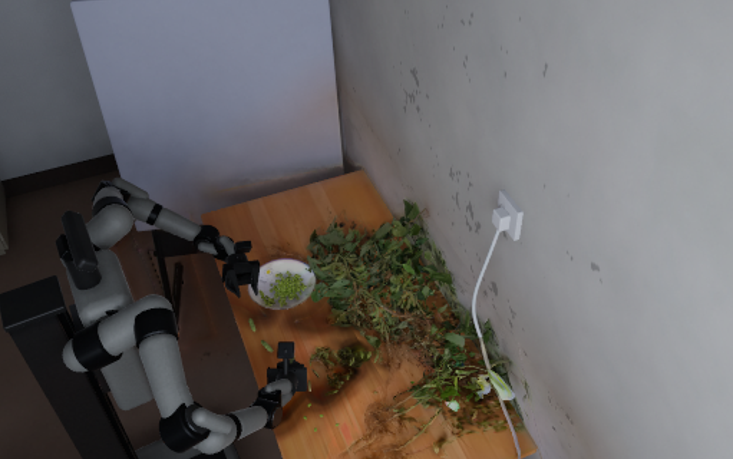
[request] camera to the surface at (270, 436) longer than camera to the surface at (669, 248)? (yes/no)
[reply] yes
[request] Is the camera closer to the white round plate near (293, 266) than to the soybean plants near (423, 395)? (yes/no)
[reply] no
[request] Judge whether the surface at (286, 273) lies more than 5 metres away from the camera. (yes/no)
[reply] no
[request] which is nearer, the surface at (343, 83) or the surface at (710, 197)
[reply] the surface at (710, 197)
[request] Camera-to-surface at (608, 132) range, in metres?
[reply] about 1.21 metres
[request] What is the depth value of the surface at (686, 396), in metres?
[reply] about 1.22 metres
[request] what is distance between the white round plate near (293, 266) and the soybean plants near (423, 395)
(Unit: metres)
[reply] about 0.65 metres
